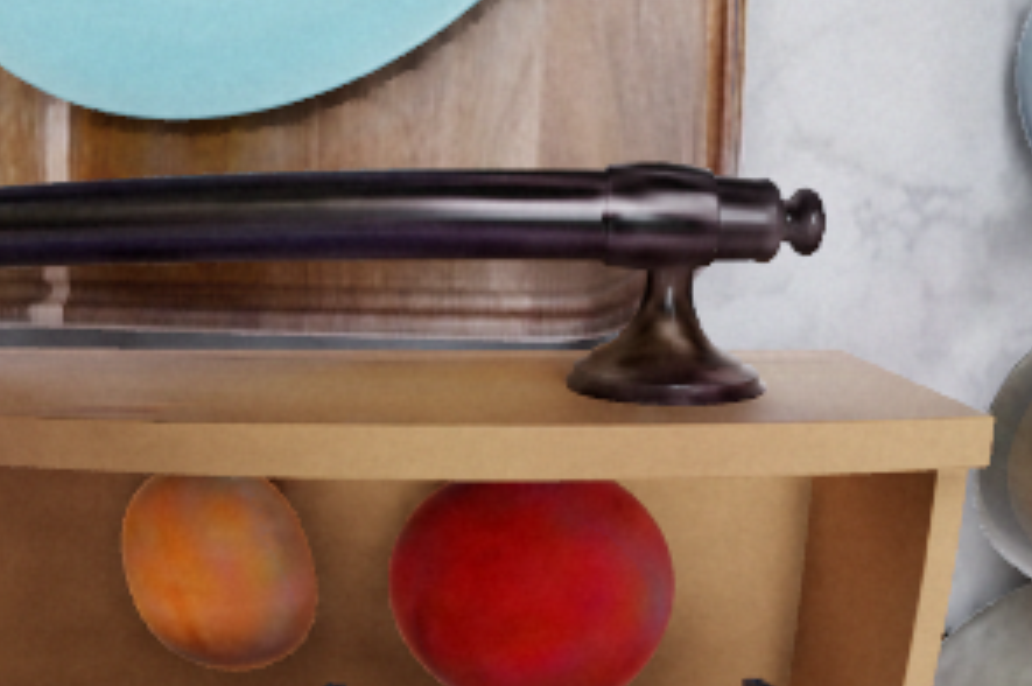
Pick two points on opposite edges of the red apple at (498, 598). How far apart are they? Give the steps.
Physical size ≈ 8.1 cm
Endpoints: (388, 598), (674, 598)
Size in pixels = 674 - 388 = 286 px
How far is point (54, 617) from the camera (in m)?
0.289
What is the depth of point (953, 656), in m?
0.307
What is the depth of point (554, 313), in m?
0.284
